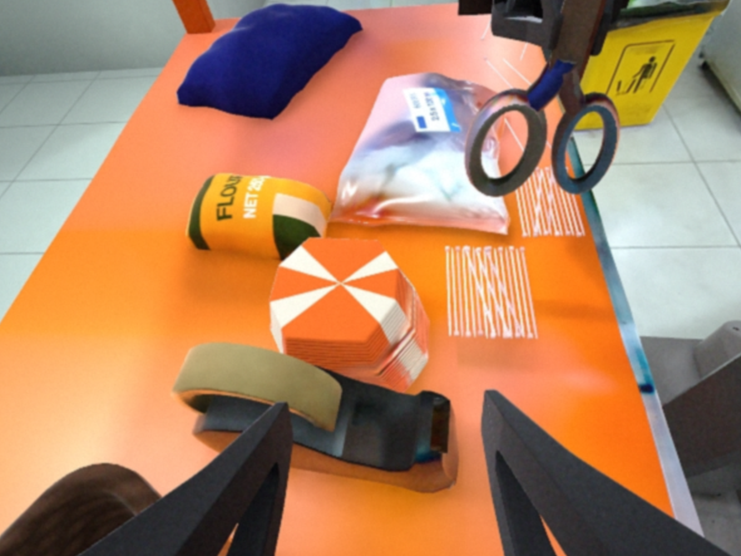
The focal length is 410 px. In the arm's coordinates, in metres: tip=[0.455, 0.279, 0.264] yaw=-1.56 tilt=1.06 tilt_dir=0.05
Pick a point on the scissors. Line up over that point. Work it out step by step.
Scissors: pixel (571, 70)
Where the gripper would land: (411, 504)
Offset right in the picture ≈ 0.089 m
Offset up in the picture ≈ 0.155 m
Picture right, in the arm's axes = (cos(yaw), sin(yaw)) = (cos(-1.56), sin(-1.56)) = (0.011, -1.000)
Picture up, in the arm's axes = (-sin(yaw), cos(yaw)) = (1.000, 0.011)
Move = offset right · picture right + offset up · picture up = 0.089 · (0.011, -1.000) + 0.155 · (1.000, 0.011) = (0.156, -0.087) m
Target = tip + move = (0.455, 0.279) + (0.156, -0.087) = (0.611, 0.192) m
Length of the move = √(0.156² + (-0.087)²) = 0.179 m
Lined up before moving (within 0.02 m)? 0.179 ≥ 0.02, so no
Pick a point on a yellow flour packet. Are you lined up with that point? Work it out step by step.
Yellow flour packet: pixel (262, 202)
Where the gripper would land: (411, 504)
Offset right in the picture ≈ -0.132 m
Offset up in the picture ≈ 0.256 m
Picture right, in the arm's axes = (cos(yaw), sin(yaw)) = (cos(-1.56), sin(-1.56)) = (0.011, -1.000)
Picture up, in the arm's axes = (-sin(yaw), cos(yaw)) = (1.000, 0.011)
Move = offset right · picture right + offset up · picture up = -0.132 · (0.011, -1.000) + 0.256 · (1.000, 0.011) = (0.255, 0.135) m
Target = tip + move = (0.455, 0.279) + (0.255, 0.135) = (0.710, 0.414) m
Length of the move = √(0.255² + 0.135²) = 0.289 m
Lined up (within 0.02 m)? 0.289 ≥ 0.02, so no
